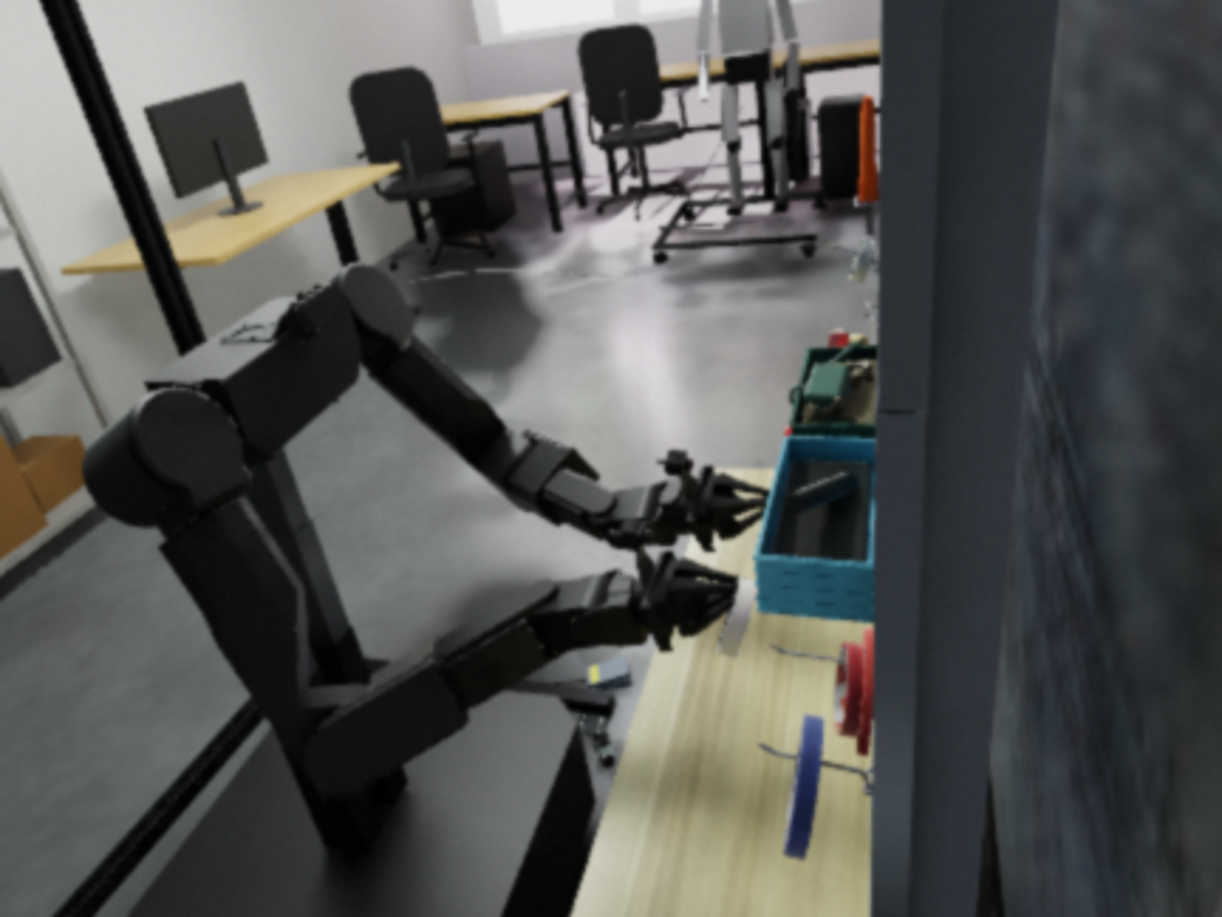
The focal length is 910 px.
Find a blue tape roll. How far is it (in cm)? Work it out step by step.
Location: (807, 768)
Opposite edges: (793, 857), (816, 716)
Span in the image = √((816 − 793)² + (857 − 716)²) = 143 px
True span ≈ 10.8 cm
Depth = focal length × true span ÷ span in the image = 910 × 10.8 ÷ 143 = 68.7 cm
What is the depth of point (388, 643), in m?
2.332
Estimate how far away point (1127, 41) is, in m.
0.600
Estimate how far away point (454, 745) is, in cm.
165.3
